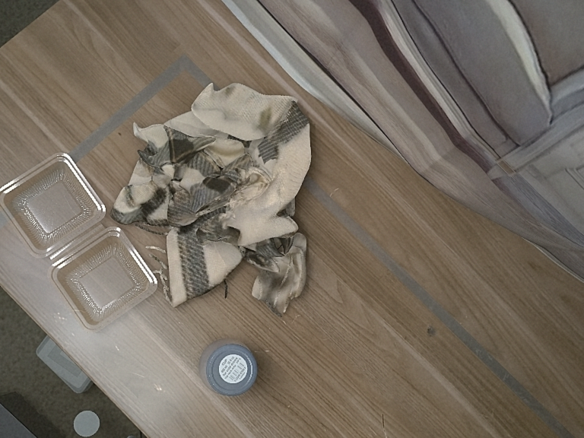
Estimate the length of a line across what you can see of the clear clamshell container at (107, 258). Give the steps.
Actual size ≈ 26.7 cm
Opposite edges: (25, 171), (124, 313)
Size in the image = √((124 - 25)² + (313 - 171)²) = 173 px
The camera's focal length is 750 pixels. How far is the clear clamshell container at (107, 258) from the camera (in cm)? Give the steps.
Depth = focal length · actual size / size in the image = 750 · 26.7 / 173 = 115.8 cm
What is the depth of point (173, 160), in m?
1.145
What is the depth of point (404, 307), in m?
1.255
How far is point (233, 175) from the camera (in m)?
1.161
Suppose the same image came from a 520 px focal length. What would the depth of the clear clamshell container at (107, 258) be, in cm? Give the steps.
Depth = focal length · actual size / size in the image = 520 · 26.7 / 173 = 80.3 cm
